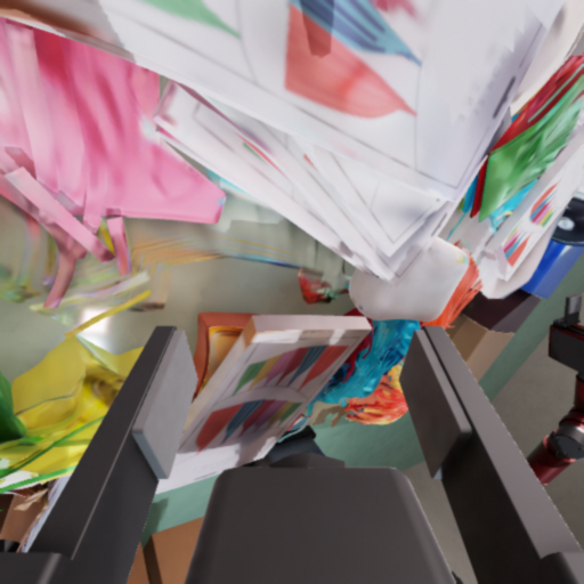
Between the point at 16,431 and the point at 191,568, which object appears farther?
the point at 16,431

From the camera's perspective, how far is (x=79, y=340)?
0.259m

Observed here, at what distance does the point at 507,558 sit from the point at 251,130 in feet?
0.634

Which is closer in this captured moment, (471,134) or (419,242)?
(471,134)

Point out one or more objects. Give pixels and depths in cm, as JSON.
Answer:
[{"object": "white flat packets", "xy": [370, 207], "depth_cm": 22.8}, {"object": "white printed card box", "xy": [569, 171], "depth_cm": 59.4}]

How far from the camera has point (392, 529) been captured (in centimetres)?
3.0

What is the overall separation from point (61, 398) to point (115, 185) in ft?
0.520

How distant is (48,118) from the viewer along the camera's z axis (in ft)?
0.552

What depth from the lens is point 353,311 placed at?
466 mm

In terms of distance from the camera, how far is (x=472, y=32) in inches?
6.86

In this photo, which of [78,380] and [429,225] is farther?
[429,225]

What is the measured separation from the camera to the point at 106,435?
0.074 meters

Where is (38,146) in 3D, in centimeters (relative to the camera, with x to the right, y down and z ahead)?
(-13.9, -7.9, 17.0)

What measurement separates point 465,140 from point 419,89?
0.062 meters

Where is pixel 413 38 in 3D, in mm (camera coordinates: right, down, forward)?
(63, -131, 162)

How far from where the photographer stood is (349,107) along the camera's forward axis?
16.7 centimetres

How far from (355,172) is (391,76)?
5.4 centimetres

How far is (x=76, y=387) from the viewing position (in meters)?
0.229
